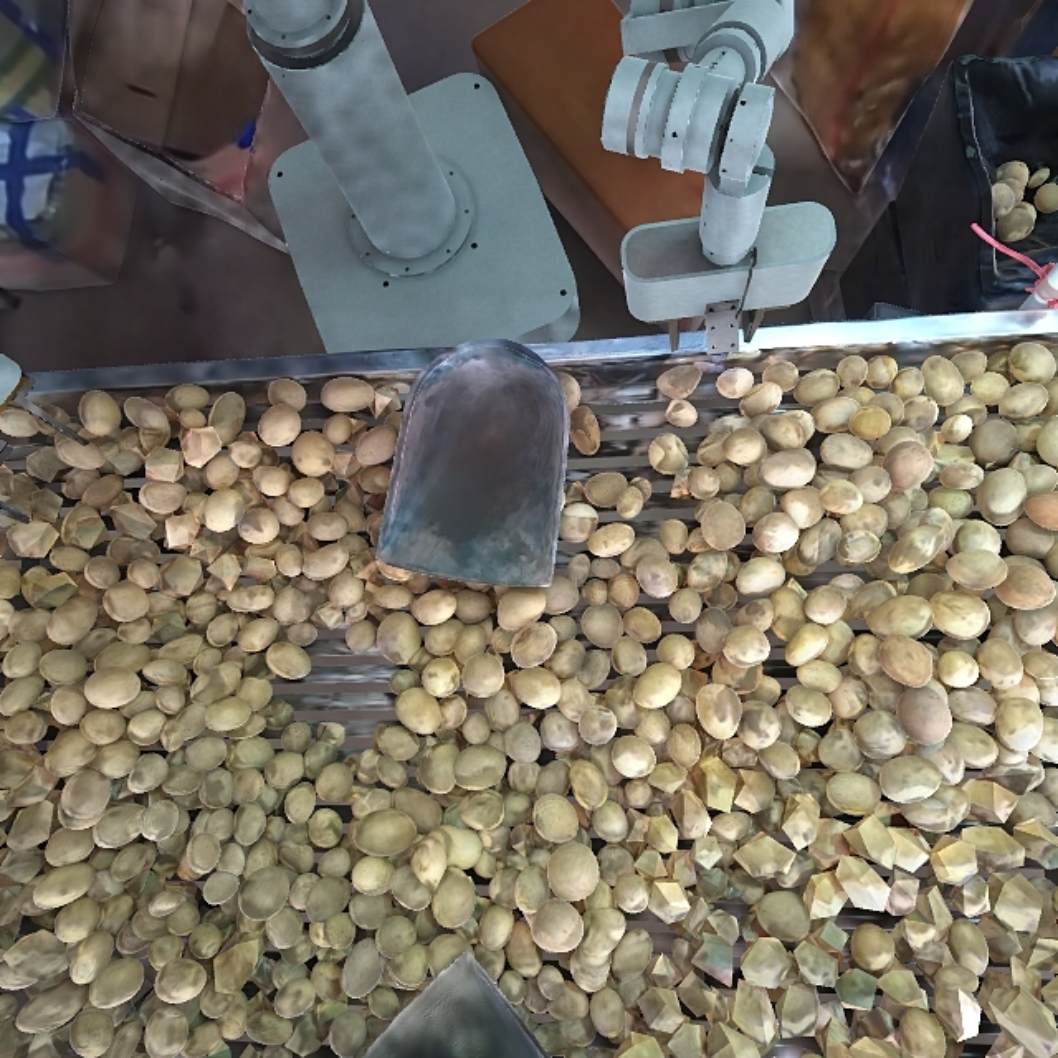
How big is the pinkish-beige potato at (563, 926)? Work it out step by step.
Real span ≈ 4.9 cm
Opposite edges: (532, 919), (583, 931)
Span in the image = sqrt((583 - 532)^2 + (931 - 919)^2) = 52 px
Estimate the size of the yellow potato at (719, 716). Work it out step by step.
Real span ≈ 5.5 cm
Opposite edges: (719, 684), (719, 738)
Span in the image = 738 - 684 = 54 px
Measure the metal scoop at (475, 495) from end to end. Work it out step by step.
Real span ≈ 25.5 cm
Opposite edges: (462, 581), (499, 338)
Span in the image = sqrt((499 - 462)^2 + (581 - 338)^2) = 246 px
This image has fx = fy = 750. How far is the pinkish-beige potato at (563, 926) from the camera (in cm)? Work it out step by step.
Depth = focal length * real span / span in the image = 750 * 4.9 / 52 = 70.7 cm
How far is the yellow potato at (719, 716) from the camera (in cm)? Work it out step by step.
Depth = focal length * real span / span in the image = 750 * 5.5 / 54 = 76.4 cm
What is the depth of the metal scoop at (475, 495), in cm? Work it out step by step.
Depth = focal length * real span / span in the image = 750 * 25.5 / 246 = 77.7 cm
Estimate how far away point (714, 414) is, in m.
0.85
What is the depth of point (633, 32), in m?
0.69
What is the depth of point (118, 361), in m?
1.91
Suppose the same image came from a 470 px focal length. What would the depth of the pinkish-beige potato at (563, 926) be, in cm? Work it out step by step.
Depth = focal length * real span / span in the image = 470 * 4.9 / 52 = 44.3 cm
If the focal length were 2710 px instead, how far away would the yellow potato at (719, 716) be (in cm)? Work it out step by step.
Depth = focal length * real span / span in the image = 2710 * 5.5 / 54 = 276.0 cm
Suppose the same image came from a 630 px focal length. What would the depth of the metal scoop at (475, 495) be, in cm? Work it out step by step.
Depth = focal length * real span / span in the image = 630 * 25.5 / 246 = 65.3 cm
